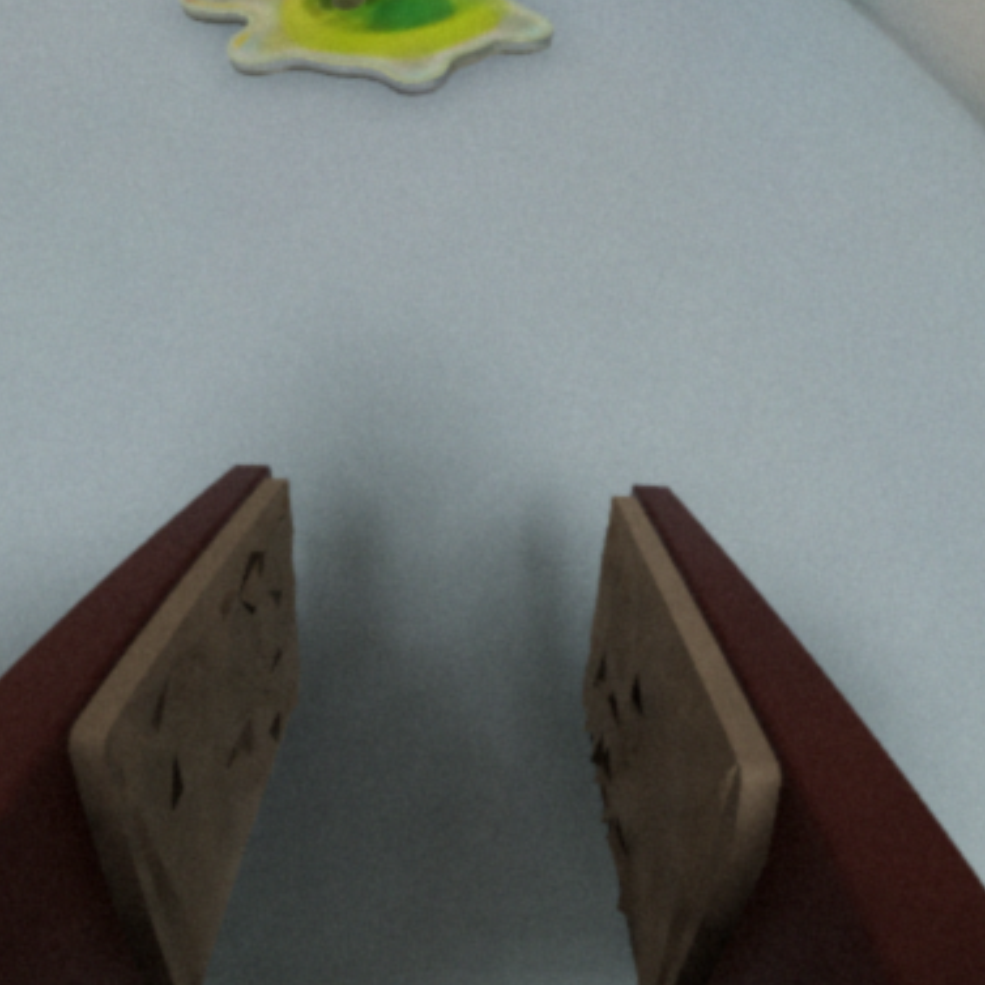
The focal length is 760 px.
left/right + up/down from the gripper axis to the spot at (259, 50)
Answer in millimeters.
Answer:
39mm to the left, then 75mm up.
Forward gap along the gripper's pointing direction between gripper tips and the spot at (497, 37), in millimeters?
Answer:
88mm.
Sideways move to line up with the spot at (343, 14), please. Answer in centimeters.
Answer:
2.3cm to the left.
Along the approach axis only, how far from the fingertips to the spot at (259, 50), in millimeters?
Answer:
87mm.
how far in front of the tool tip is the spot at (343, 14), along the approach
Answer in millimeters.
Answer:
92mm.
